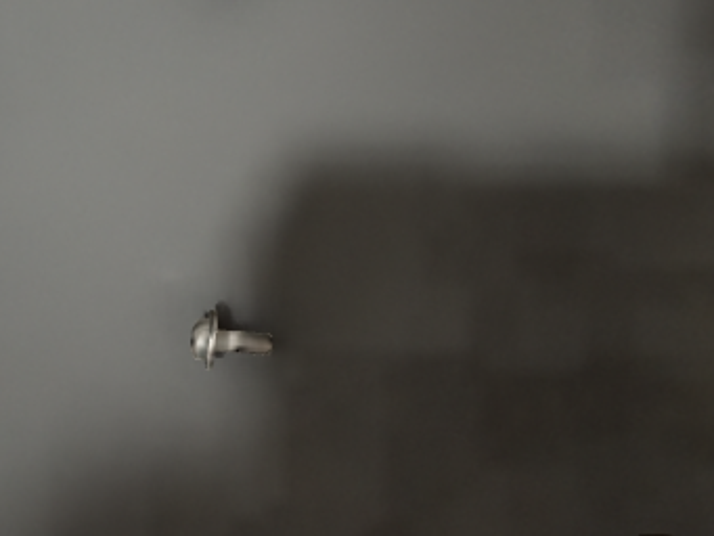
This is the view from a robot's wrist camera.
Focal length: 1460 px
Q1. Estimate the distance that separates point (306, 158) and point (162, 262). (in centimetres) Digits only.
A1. 2

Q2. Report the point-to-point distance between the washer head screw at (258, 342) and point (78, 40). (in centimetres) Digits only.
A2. 4

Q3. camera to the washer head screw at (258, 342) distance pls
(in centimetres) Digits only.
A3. 19

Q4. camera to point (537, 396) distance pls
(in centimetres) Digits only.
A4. 19

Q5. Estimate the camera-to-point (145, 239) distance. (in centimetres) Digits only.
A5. 19

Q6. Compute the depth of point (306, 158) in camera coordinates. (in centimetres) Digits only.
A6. 18

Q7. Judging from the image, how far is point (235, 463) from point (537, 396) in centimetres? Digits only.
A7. 4

